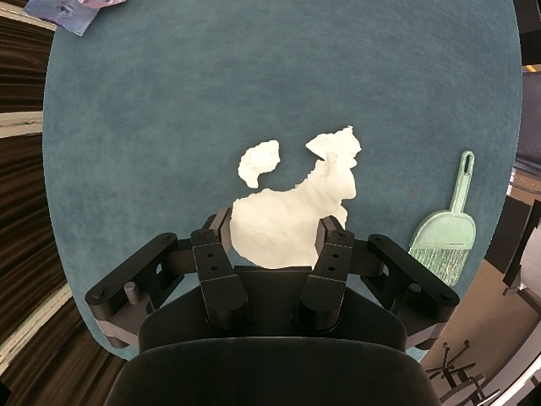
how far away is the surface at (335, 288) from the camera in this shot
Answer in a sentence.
The surface at (335, 288) has a depth from the camera of 6.3 cm.
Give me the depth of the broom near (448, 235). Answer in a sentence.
The broom near (448, 235) has a depth from the camera of 23.6 cm.
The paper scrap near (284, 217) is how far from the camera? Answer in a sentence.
The paper scrap near (284, 217) is at a depth of 12.8 cm.
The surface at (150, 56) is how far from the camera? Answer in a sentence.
The camera sees the surface at (150, 56) at a depth of 19.0 cm.
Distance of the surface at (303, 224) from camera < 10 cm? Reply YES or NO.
NO.
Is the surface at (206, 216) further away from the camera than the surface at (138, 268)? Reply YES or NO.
YES.
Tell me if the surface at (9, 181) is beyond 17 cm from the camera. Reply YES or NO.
YES.
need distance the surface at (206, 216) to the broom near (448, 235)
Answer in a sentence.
The direct distance between the surface at (206, 216) and the broom near (448, 235) works out to 29.7 cm.
